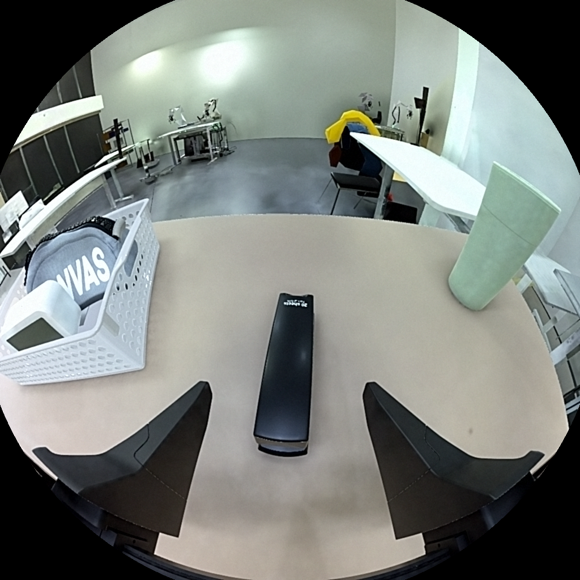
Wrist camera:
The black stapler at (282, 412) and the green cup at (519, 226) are 9 inches apart.
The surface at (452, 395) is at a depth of 5 inches.
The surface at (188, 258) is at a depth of 10 inches.
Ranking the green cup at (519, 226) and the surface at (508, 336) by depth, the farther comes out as the surface at (508, 336).
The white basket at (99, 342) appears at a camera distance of 4 inches.
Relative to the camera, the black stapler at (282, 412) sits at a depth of 4 inches.
